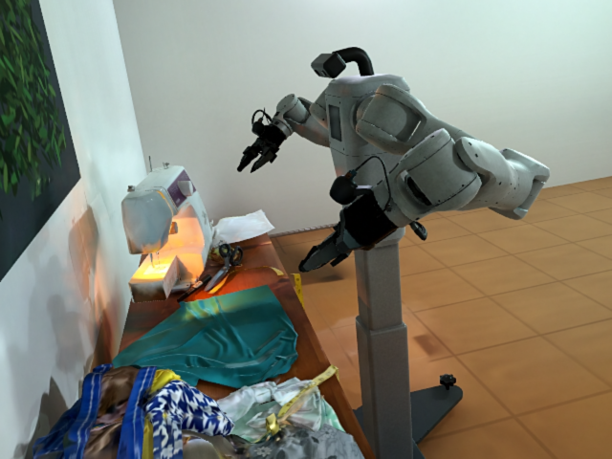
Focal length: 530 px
Prompt: What is the distance between the camera and the black handled scissors @ (x=214, y=280) (mm)?
Response: 1473 mm

Prompt: does pixel (x=207, y=333) sit further than 900 mm away from the lens
Response: yes

Prompt: Which is the more faraway one, the yellow cloth @ (x=167, y=377) or the yellow tape measure @ (x=327, y=374)?
Response: the yellow tape measure

Prompt: Let me check the distance from the yellow cloth @ (x=167, y=377) to the black handled scissors @ (x=214, y=280). In mm, please.
Response: 660 mm

